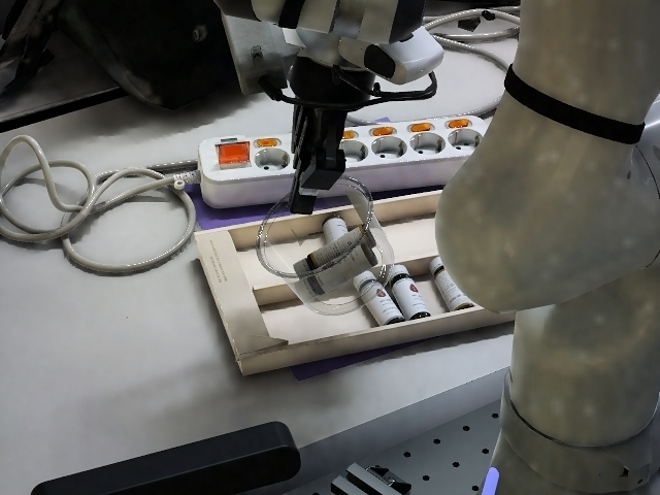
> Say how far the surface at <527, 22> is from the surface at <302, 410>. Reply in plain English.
Somewhere around 0.65 m.
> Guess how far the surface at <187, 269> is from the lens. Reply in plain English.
1.81 m.
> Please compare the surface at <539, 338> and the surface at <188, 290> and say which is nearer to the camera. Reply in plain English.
Should be the surface at <539, 338>.
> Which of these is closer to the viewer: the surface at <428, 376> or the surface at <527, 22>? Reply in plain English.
Pretty sure it's the surface at <527, 22>.
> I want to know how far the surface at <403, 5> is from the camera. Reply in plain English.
Looks like 1.41 m.
